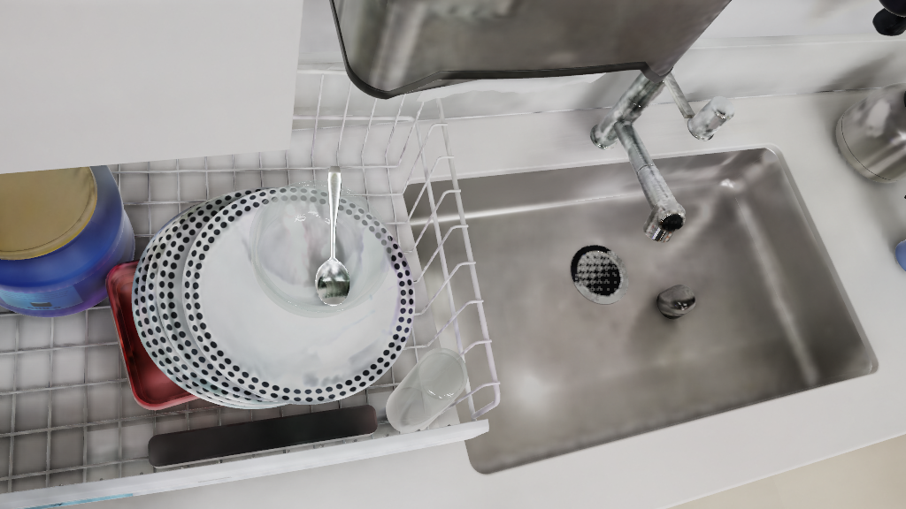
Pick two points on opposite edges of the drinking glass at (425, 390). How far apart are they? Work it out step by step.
Real size ≈ 5.4 cm
Edges: (408, 373), (444, 409)
Size in the image = √((444 − 408)² + (409 − 373)²) = 51 px
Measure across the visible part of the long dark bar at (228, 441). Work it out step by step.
Real size ≈ 24.9 cm
Edges: (147, 453), (376, 420)
Size in the image = √((376 − 147)² + (453 − 420)²) = 231 px
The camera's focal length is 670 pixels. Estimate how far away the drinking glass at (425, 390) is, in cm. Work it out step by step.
Distance from the camera = focal length × real size ÷ size in the image = 670 × 5.4 ÷ 51 = 70.9 cm
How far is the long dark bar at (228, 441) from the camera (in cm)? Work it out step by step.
Distance from the camera = focal length × real size ÷ size in the image = 670 × 24.9 ÷ 231 = 72.2 cm
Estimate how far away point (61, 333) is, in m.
0.77
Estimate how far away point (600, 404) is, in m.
1.07
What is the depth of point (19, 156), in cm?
35.0
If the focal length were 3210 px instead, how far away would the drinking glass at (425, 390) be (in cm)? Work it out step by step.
Distance from the camera = focal length × real size ÷ size in the image = 3210 × 5.4 ÷ 51 = 339.9 cm
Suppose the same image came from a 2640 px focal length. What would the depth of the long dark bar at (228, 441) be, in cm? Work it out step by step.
Distance from the camera = focal length × real size ÷ size in the image = 2640 × 24.9 ÷ 231 = 284.6 cm
